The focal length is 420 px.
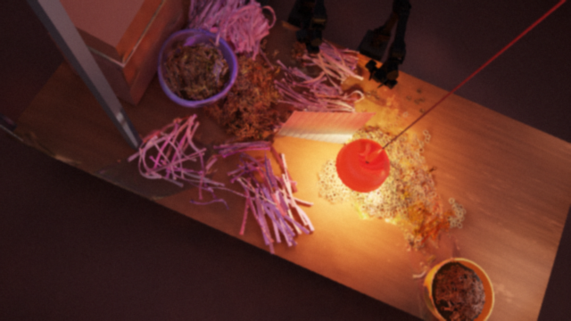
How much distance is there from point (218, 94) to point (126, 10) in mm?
552

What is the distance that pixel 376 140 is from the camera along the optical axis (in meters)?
2.287

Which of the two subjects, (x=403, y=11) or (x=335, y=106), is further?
(x=335, y=106)

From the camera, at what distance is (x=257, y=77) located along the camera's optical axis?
2264mm

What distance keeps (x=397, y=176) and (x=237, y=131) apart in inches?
34.71

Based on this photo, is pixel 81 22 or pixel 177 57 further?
pixel 177 57

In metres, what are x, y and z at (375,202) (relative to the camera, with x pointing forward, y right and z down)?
(2.189, 0.466, 0.220)

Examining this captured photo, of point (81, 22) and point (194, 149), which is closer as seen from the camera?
point (81, 22)

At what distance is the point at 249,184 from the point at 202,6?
1008 mm

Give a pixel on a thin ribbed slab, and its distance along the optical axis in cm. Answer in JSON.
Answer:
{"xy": [305, 126], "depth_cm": 202.1}

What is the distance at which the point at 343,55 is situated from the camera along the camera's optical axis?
238.5 cm

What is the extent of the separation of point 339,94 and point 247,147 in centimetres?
59.6

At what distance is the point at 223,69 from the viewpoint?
85.55 inches

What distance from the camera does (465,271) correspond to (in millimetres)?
2060

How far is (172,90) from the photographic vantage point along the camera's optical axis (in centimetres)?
213.5

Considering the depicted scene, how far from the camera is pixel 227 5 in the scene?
87.71 inches

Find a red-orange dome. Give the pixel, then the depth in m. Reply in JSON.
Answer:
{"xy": [353, 159], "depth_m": 1.980}

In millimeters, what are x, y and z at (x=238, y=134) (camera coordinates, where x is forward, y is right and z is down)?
(2203, -245, -138)

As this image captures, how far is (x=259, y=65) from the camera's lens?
229.5cm
